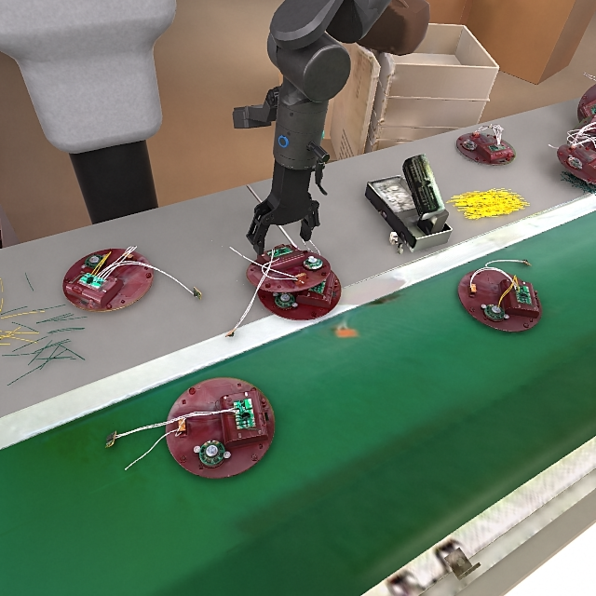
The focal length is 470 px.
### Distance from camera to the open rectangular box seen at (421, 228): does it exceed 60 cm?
Yep

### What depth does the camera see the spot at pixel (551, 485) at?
52.5 cm

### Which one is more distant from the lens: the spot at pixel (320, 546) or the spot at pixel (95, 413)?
The spot at pixel (95, 413)

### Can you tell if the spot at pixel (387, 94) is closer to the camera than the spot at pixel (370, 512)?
Nope

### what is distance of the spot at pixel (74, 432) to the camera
53.5 cm

